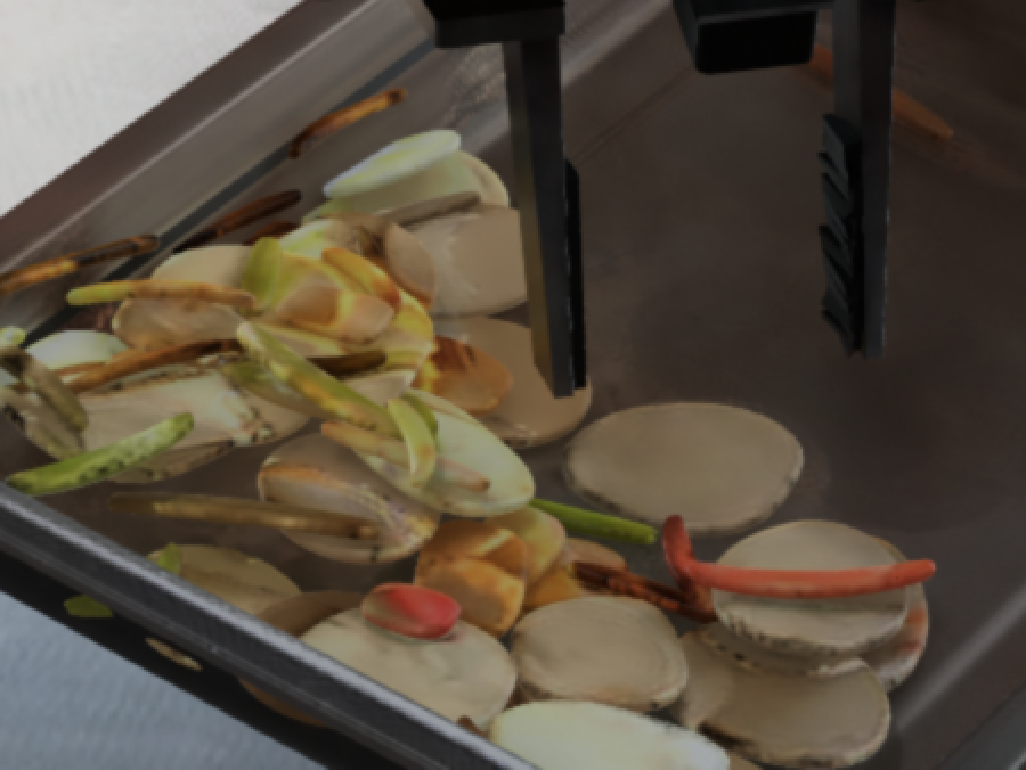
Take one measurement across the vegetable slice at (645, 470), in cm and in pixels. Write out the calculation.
Physical span ≈ 5.0 cm
Edges: (560, 470), (800, 470)
Span in pixels = 800 - 560 = 240 px
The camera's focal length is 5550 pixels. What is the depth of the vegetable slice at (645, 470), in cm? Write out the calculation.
Depth = focal length * physical span / span in pixels = 5550 * 5.0 / 240 = 115.6 cm
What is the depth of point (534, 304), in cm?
114.2
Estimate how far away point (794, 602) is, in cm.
112.5
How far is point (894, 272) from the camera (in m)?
1.229
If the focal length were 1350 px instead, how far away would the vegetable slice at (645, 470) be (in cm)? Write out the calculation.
Depth = focal length * physical span / span in pixels = 1350 * 5.0 / 240 = 28.1 cm
